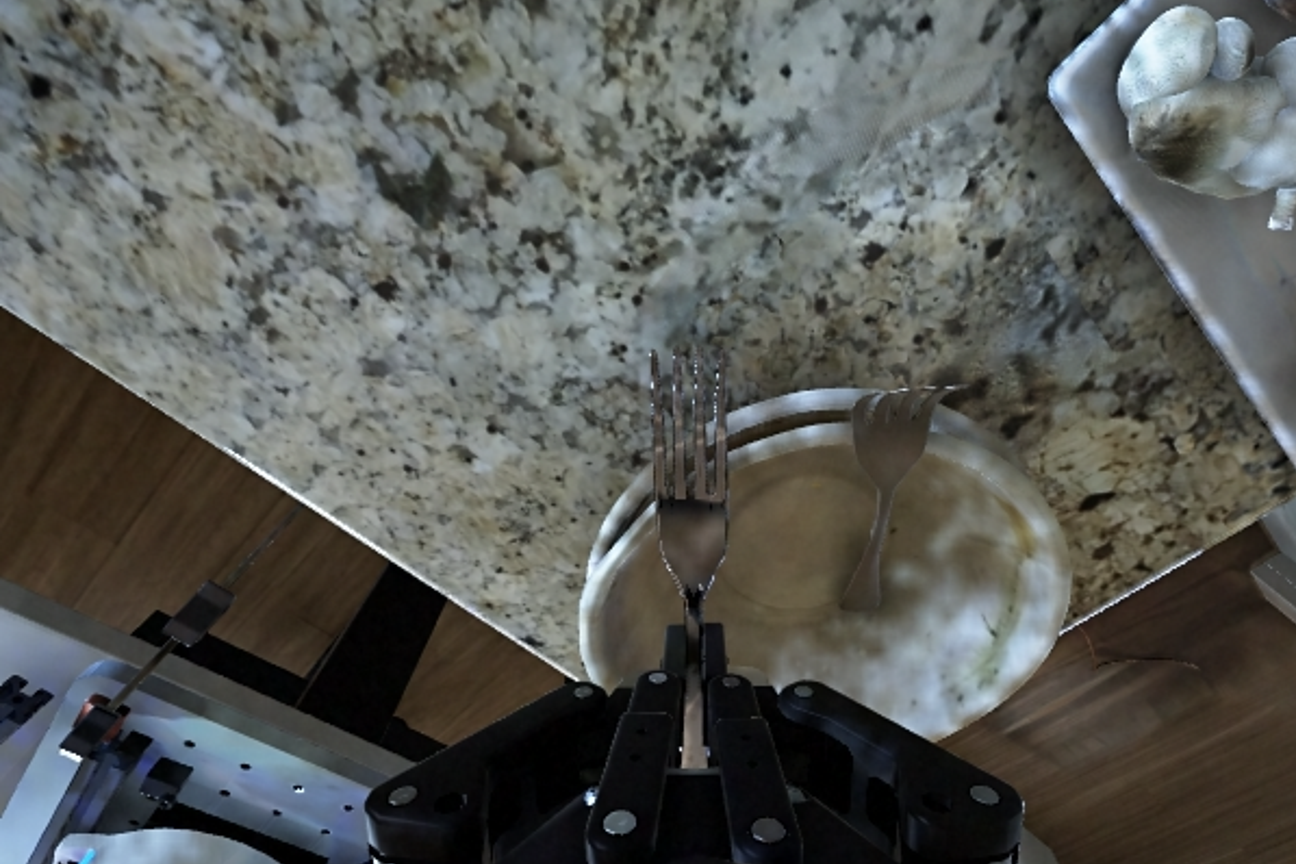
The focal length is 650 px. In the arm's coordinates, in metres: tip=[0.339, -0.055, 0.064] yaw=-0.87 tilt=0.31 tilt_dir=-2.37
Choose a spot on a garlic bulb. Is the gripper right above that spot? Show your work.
Garlic bulb: pixel (1171, 74)
Where the gripper would land: (689, 506)
Gap right in the picture ≈ 0.143 m
Gap up in the picture ≈ 0.163 m
Picture right, in the arm's axes = (cos(yaw), sin(yaw)) = (cos(-0.87), sin(-0.87)) = (0.645, -0.764)
Picture up, in the arm's axes = (-sin(yaw), cos(yaw)) = (0.764, 0.645)
Move = gap right * picture right + gap up * picture up = 0.143 * (0.645, -0.764) + 0.163 * (0.764, 0.645) = (0.217, -0.004) m
New position = tip + move = (0.339, -0.055) + (0.217, -0.004) = (0.556, -0.059) m
Length of the move = sqrt(0.217^2 + (-0.004)^2) = 0.217 m
Lined up (within 0.02 m)? 0.217 >= 0.02, so no
